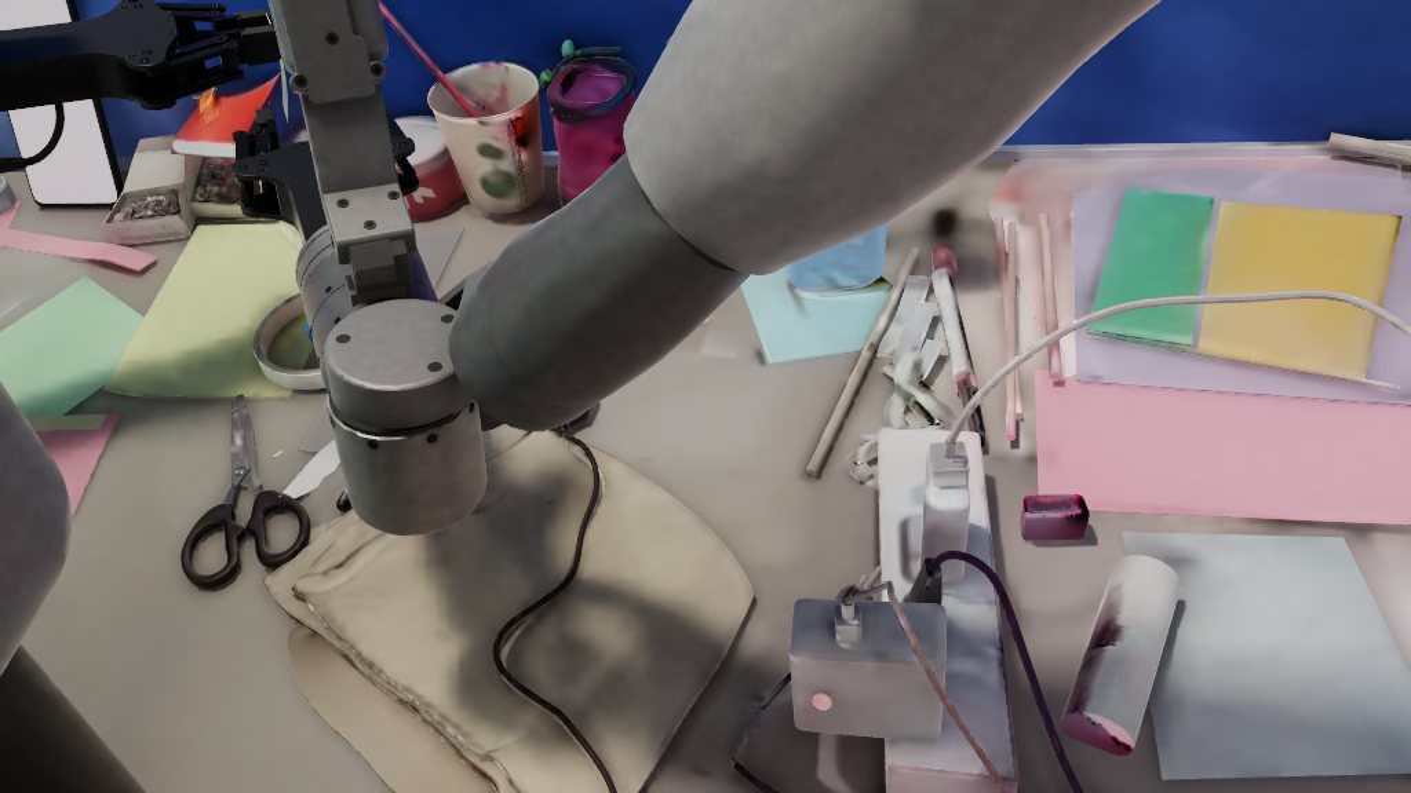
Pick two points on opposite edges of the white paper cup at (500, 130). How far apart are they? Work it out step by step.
Real size ≈ 10.3 cm
Endpoints: (472, 64), (531, 204)
Size in the image = √((531 − 472)² + (204 − 64)²) = 152 px
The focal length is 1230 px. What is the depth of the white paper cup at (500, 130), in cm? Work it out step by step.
Distance = focal length × real size ÷ size in the image = 1230 × 10.3 ÷ 152 = 83.3 cm
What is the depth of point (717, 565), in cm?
61.5
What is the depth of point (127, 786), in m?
0.44
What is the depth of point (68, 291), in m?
0.83
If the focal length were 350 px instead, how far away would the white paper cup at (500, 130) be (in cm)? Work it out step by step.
Distance = focal length × real size ÷ size in the image = 350 × 10.3 ÷ 152 = 23.7 cm
